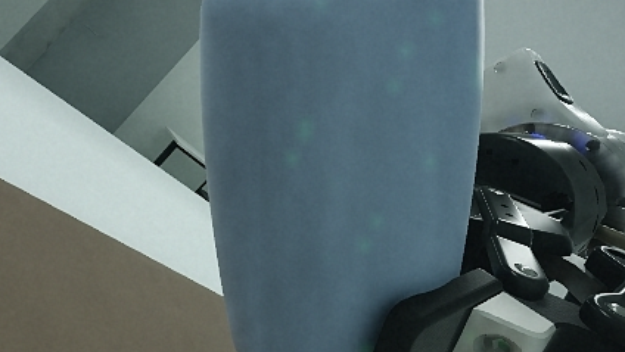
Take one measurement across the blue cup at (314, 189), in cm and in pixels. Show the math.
Physical span ≈ 5.6 cm
Opposite edges: (208, 189), (473, 189)
Span in the image = 473 - 208 = 265 px
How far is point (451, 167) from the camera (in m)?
0.062
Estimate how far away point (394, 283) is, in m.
0.069
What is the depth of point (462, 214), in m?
0.073
